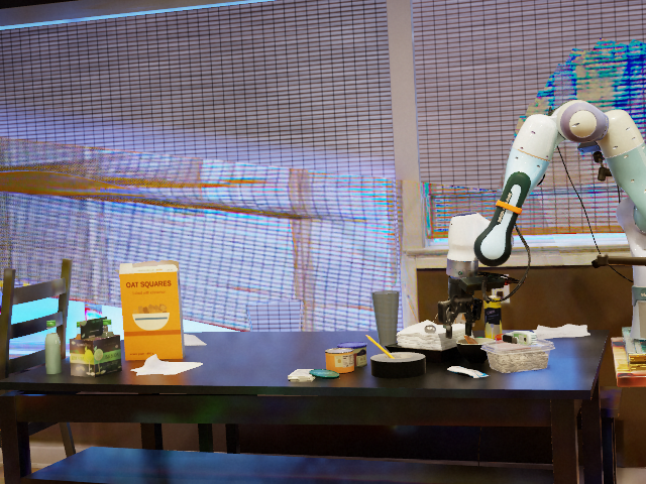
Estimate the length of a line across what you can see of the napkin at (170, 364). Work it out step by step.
Real span: about 18.3 cm
Endpoints: (144, 364), (202, 364)
Span in the image = 202 - 144 = 58 px
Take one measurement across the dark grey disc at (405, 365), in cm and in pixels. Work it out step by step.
Real span: about 15.4 cm
Endpoints: (370, 365), (425, 365)
Span in the image = 425 - 370 = 55 px
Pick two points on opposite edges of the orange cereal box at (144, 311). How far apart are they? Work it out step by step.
Real span: about 19.7 cm
Endpoints: (122, 313), (181, 308)
Span in the image = sqrt((181 - 122)^2 + (313 - 308)^2) = 59 px
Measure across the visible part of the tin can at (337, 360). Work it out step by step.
Real span: about 8.1 cm
Endpoints: (326, 360), (354, 360)
Span in the image = 354 - 326 = 28 px
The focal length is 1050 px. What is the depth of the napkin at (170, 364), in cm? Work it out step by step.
Depth = focal length * real span / span in the image = 1050 * 18.3 / 58 = 331.3 cm
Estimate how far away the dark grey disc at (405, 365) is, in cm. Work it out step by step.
Depth = focal length * real span / span in the image = 1050 * 15.4 / 55 = 294.0 cm
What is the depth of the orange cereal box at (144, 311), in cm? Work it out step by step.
Depth = focal length * real span / span in the image = 1050 * 19.7 / 59 = 350.6 cm
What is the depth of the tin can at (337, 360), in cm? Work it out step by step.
Depth = focal length * real span / span in the image = 1050 * 8.1 / 28 = 303.8 cm
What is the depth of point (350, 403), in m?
2.85
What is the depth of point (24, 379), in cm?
319.7
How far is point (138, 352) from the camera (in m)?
3.43
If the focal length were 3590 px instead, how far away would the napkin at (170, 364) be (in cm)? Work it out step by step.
Depth = focal length * real span / span in the image = 3590 * 18.3 / 58 = 1132.7 cm
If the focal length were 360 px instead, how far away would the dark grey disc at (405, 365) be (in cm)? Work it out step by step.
Depth = focal length * real span / span in the image = 360 * 15.4 / 55 = 100.8 cm
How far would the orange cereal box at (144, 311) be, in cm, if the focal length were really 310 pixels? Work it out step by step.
Depth = focal length * real span / span in the image = 310 * 19.7 / 59 = 103.5 cm
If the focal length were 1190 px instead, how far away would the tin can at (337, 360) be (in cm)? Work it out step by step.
Depth = focal length * real span / span in the image = 1190 * 8.1 / 28 = 344.2 cm
